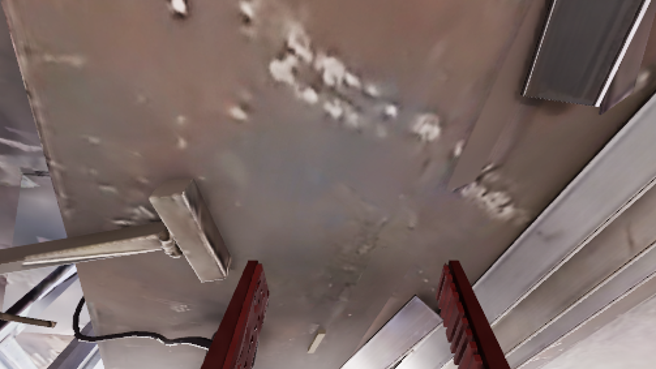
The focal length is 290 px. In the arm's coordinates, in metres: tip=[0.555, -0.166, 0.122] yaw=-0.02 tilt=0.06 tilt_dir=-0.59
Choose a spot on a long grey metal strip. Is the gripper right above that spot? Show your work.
Long grey metal strip: pixel (403, 330)
Going straight down, the gripper lands at: (342, 147)
Error right in the picture ≈ 0.071 m
Error up in the picture ≈ -0.248 m
Picture right, in the arm's axes = (cos(yaw), sin(yaw)) = (cos(-0.02), sin(-0.02)) = (1.000, -0.020)
Picture up, in the arm's axes = (-sin(yaw), cos(yaw)) = (0.020, 1.000)
Move = error right · picture right + error up · picture up = 0.071 · (1.000, -0.020) + (-0.248) · (0.020, 1.000) = (0.066, -0.249) m
Goal = tip + move = (0.555, -0.166) + (0.066, -0.249) = (0.621, -0.415) m
Length of the move = √(0.066² + (-0.249)²) = 0.258 m
Lined up (within 0.02 m)? 0.258 ≥ 0.02, so no
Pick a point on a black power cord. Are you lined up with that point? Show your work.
Black power cord: pixel (200, 343)
Going straight down, the gripper lands at: (342, 147)
Error right in the picture ≈ -0.141 m
Error up in the picture ≈ -0.185 m
Picture right, in the arm's axes = (cos(yaw), sin(yaw)) = (cos(-0.02), sin(-0.02)) = (1.000, -0.020)
Picture up, in the arm's axes = (-sin(yaw), cos(yaw)) = (0.020, 1.000)
Move = error right · picture right + error up · picture up = -0.141 · (1.000, -0.020) + (-0.185) · (0.020, 1.000) = (-0.145, -0.182) m
Goal = tip + move = (0.555, -0.166) + (-0.145, -0.182) = (0.410, -0.348) m
Length of the move = √((-0.145)² + (-0.182)²) = 0.233 m
Lined up (within 0.02 m)? 0.233 ≥ 0.02, so no
